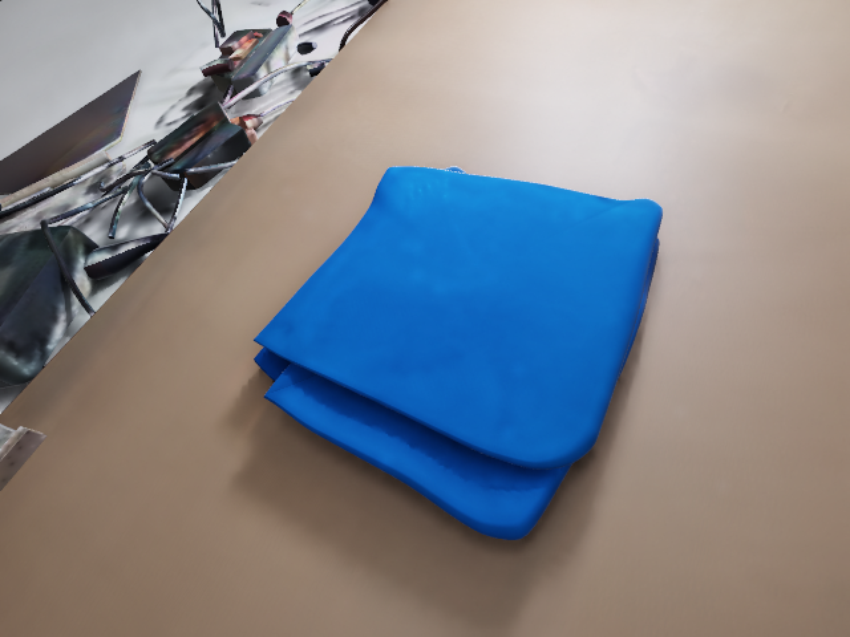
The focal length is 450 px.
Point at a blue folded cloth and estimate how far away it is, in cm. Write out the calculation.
Location: (429, 337)
Endpoints: (349, 234), (612, 395)
Size in pixels = sqrt((612 - 349)^2 + (395 - 234)^2) = 308 px
Physical size ≈ 18.2 cm
Distance = focal length * physical size / size in pixels = 450 * 18.2 / 308 = 26.6 cm
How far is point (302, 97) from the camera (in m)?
0.427
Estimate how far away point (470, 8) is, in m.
0.456
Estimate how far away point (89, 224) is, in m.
0.414
